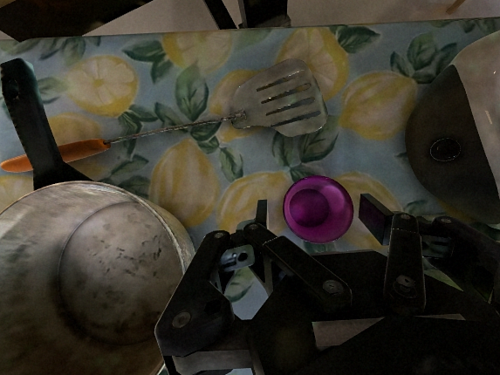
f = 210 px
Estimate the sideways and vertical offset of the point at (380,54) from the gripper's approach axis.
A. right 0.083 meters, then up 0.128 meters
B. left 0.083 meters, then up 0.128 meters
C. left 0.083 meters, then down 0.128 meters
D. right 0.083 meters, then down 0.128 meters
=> A. right 0.083 meters, then up 0.128 meters
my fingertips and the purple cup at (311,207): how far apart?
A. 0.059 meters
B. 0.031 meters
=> B. 0.031 meters
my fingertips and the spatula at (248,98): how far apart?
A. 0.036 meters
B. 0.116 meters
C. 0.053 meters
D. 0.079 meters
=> B. 0.116 meters
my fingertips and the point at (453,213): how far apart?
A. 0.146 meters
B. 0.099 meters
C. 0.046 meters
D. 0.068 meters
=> A. 0.146 meters
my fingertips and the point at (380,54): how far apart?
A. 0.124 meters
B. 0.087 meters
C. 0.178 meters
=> C. 0.178 meters
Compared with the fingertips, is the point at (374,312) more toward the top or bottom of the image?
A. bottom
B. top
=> A. bottom
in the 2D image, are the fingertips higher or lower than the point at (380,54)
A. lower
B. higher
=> A. lower
